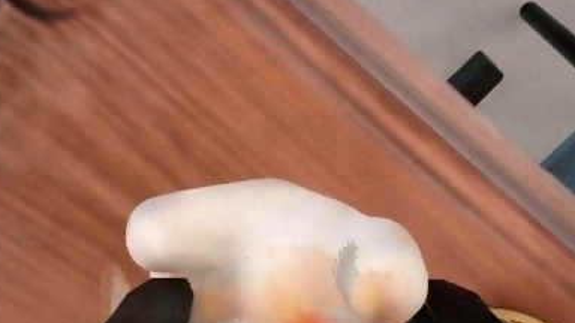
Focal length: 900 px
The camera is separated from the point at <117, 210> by 24.7cm.
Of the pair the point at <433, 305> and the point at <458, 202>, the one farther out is the point at <458, 202>.
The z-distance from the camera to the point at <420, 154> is 24.2cm.
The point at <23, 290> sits 25.7cm from the camera.
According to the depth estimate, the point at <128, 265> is 25.4cm from the camera.
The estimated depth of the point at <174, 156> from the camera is 24.1cm.
